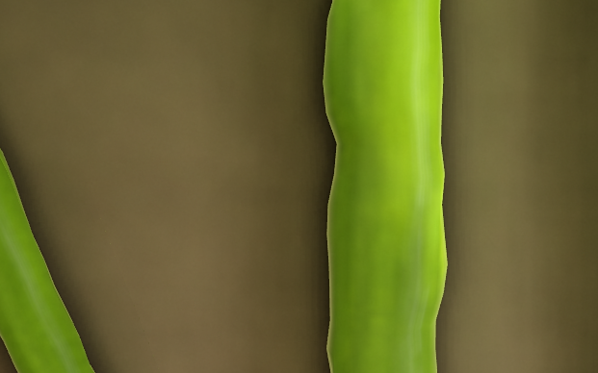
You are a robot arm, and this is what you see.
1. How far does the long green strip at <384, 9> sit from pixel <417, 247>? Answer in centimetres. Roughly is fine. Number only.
4
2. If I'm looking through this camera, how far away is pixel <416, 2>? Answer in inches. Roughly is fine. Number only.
5
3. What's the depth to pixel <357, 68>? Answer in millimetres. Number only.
136
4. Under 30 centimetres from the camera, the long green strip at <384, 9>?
yes
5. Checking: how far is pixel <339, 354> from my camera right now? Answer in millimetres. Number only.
143
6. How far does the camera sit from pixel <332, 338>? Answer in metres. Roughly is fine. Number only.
0.15
